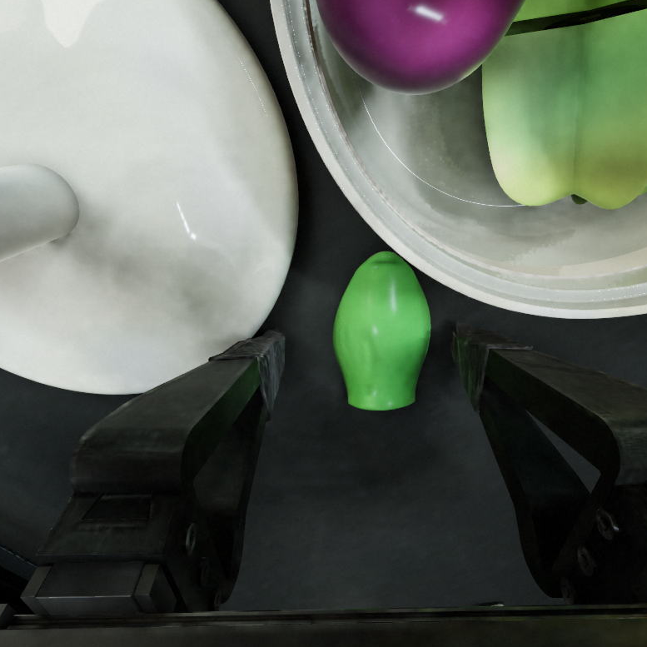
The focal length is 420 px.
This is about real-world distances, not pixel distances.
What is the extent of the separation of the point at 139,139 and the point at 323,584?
8.49 inches

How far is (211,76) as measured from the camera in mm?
107

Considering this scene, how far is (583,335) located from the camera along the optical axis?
0.477 ft

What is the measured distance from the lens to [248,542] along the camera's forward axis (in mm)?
203

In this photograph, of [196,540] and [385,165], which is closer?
[196,540]

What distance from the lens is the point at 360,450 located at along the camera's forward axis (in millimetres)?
174

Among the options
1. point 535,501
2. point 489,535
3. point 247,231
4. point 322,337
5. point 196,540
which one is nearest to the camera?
point 196,540

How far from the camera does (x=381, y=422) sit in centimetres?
16.7

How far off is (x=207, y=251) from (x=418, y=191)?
64 millimetres

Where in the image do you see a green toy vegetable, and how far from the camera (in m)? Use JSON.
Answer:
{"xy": [569, 113], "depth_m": 0.086}

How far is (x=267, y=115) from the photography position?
0.111 metres

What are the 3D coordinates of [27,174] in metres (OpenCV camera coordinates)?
(-0.073, -0.037, 0.107)

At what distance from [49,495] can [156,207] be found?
0.155m

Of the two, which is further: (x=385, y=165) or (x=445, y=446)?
(x=445, y=446)

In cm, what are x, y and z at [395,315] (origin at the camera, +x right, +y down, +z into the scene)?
(2.4, -0.3, 13.6)

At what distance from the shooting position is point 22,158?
116 millimetres

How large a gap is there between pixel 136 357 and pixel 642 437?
0.140 meters

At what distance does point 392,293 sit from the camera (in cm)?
13.5
